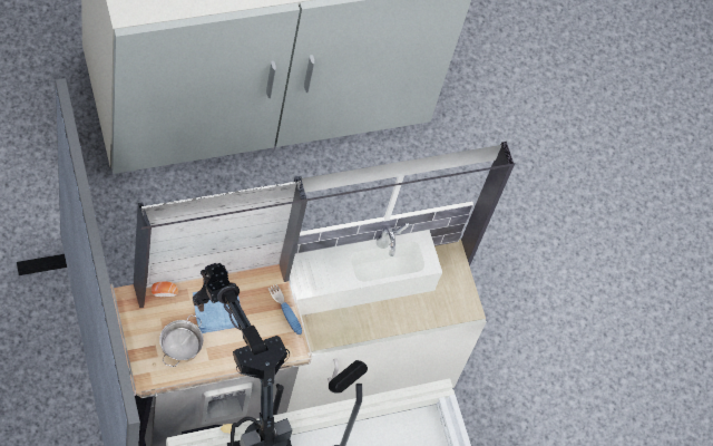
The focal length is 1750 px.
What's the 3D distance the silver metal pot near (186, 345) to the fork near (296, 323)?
~0.8 feet.
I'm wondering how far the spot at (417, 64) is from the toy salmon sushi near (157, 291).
~3.4 feet.
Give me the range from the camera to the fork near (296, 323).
~13.1 feet.
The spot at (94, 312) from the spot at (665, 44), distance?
~6.8 feet.
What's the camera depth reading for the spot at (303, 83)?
~14.8 feet.
